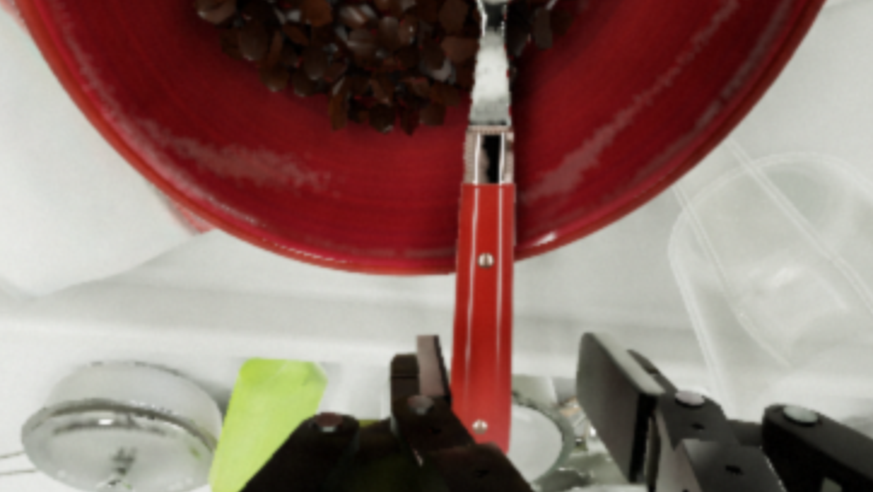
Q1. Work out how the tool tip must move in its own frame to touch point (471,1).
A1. 9 mm left, 98 mm up, 35 mm forward

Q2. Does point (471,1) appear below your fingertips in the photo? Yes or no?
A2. no

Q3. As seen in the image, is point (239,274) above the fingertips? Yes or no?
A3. yes

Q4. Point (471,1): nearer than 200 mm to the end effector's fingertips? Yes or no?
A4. yes

